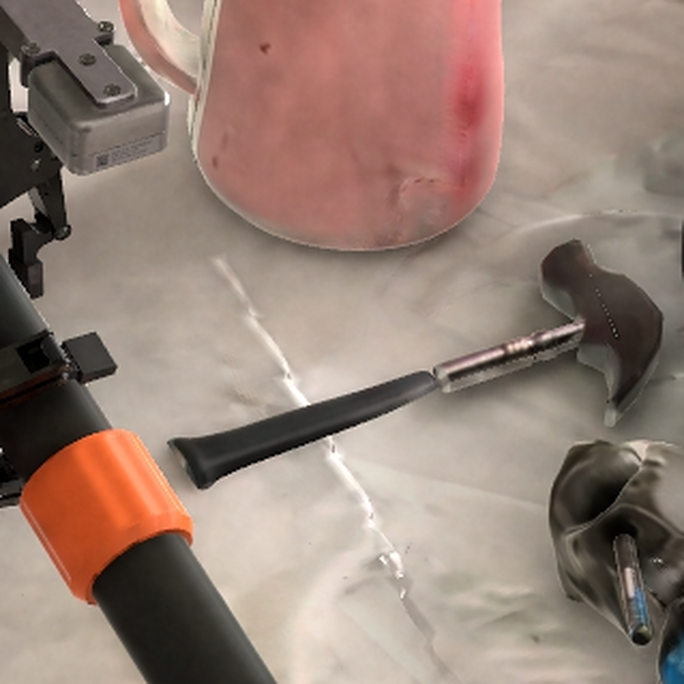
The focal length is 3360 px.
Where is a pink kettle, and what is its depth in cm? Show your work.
Position in the image: (296, 39)
Opposite edges: (139, 55), (501, 55)
Size in the image = 501 − 139 = 362 px
Physical size ≈ 18.7 cm
Distance = focal length × physical size ÷ size in the image = 3360 × 18.7 ÷ 362 = 173.6 cm
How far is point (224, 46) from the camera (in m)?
1.703
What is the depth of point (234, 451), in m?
1.602
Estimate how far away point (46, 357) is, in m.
1.361
